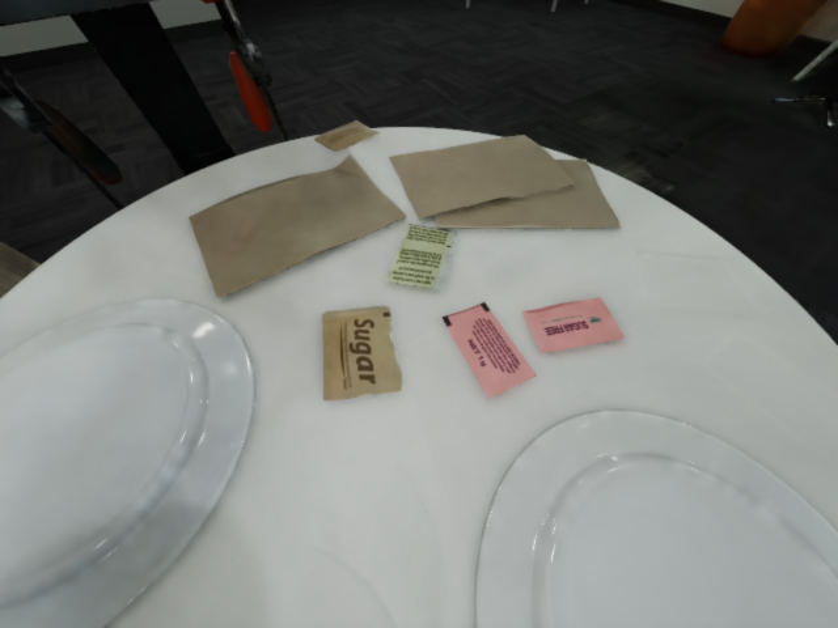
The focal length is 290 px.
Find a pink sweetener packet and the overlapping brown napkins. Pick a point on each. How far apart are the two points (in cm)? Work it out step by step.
Pink sweetener packet: pixel (584, 326), depth ≈ 19.9 cm
Overlapping brown napkins: pixel (444, 178), depth ≈ 28.8 cm
Offset across the image ≈ 17.0 cm
Depth offset = 28.8 − 19.9 = 8.9 cm
Distance = √(offset across the image² + depth offset²) = √(17.0² + 8.9²) = 19.2 cm
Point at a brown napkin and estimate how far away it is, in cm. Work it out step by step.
Pixel: (257, 253)
Edges: (203, 257), (374, 184)
Apparent span = √((374 − 203)² + (257 − 184)²) = 186 px
Physical span ≈ 16.4 cm
Distance = focal length × physical span / apparent span = 290 × 16.4 / 186 = 25.6 cm
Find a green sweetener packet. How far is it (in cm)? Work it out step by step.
Pixel: (422, 242)
Edges: (398, 251), (449, 264)
Apparent span = √((449 − 398)² + (264 − 251)²) = 53 px
Physical span ≈ 4.4 cm
Distance = focal length × physical span / apparent span = 290 × 4.4 / 53 = 24.1 cm
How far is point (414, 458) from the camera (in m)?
0.159
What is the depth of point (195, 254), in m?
0.239
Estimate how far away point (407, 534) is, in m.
0.141
